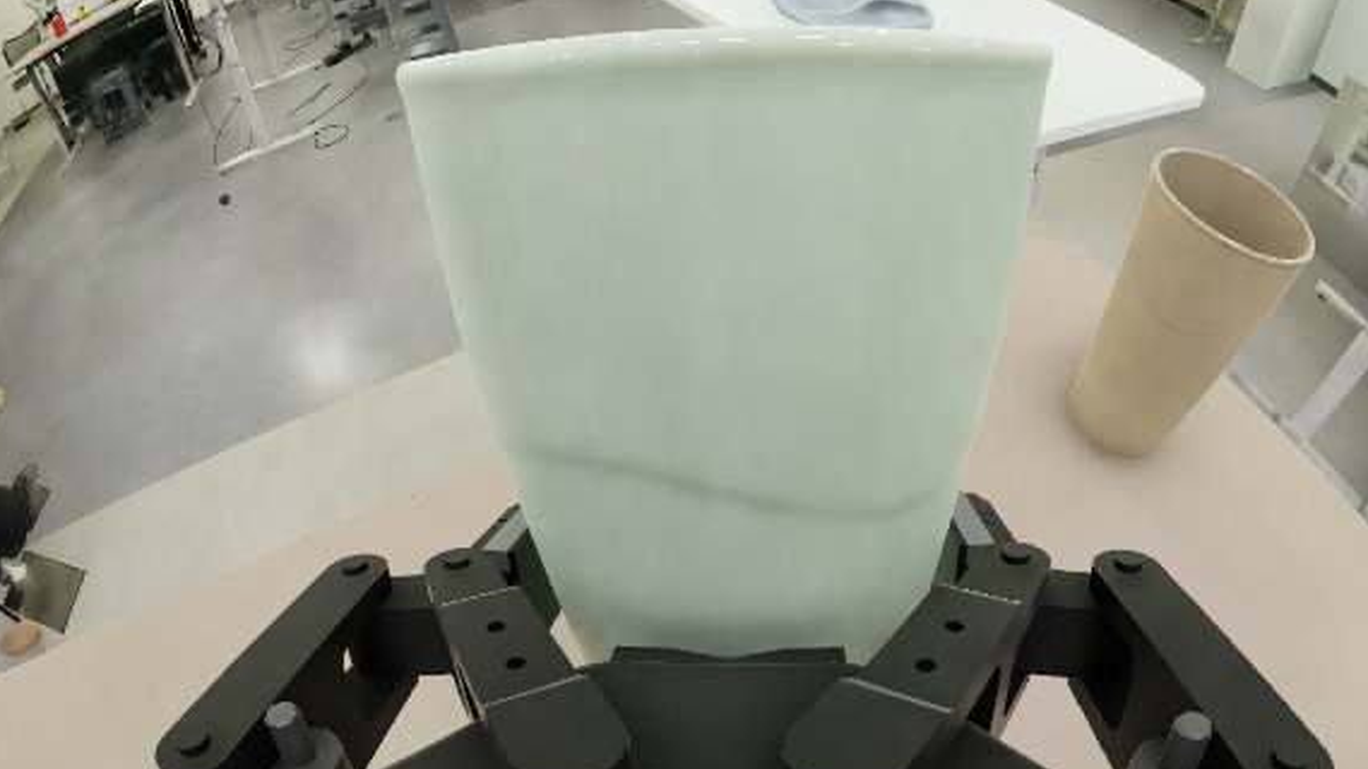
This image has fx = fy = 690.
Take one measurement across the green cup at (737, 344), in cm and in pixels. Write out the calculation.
True size ~ 6.5 cm
Opposite edges: (461, 342), (999, 347)
Size in pixels = sqrt((999 - 461)**2 + (347 - 342)**2) = 538 px
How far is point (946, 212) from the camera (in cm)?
6.3
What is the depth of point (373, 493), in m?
1.36
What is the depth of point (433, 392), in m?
1.56
